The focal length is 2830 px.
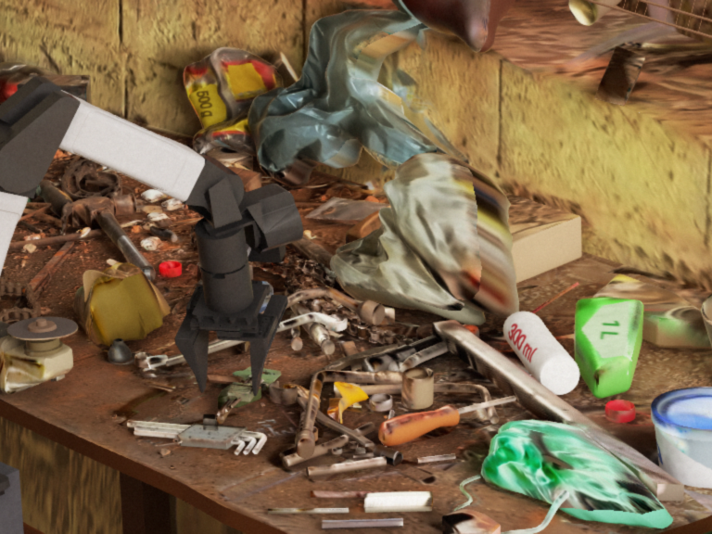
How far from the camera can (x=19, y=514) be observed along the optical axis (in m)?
3.222

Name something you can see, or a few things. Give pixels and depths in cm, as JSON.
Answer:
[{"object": "green bottle", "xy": [602, 334], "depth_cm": 340.0}, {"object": "light grey plastic bag", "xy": [416, 257], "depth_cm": 356.8}, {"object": "green plastic bag", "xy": [618, 494], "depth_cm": 305.8}, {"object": "blue-grey plastic bag", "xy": [326, 122], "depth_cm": 396.4}]

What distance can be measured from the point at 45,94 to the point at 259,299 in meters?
0.371

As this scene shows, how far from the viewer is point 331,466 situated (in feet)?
10.396

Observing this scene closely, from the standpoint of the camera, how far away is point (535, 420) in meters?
3.229

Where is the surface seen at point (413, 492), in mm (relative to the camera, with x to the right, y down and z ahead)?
(63, 247, 3093)

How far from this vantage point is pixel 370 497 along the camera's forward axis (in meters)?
3.086

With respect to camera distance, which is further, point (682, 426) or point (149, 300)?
point (149, 300)

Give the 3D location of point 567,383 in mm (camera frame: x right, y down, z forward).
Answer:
(251, 138, 3347)

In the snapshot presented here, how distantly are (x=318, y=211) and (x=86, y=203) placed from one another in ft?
1.061

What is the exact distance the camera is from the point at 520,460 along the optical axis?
10.296ft

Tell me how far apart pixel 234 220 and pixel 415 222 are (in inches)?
15.57

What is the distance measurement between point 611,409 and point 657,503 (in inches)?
11.13

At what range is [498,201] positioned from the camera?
3607mm

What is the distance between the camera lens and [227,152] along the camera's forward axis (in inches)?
162.28

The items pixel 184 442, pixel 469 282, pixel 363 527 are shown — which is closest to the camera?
pixel 363 527

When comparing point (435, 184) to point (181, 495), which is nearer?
point (181, 495)

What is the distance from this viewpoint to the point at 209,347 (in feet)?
11.374
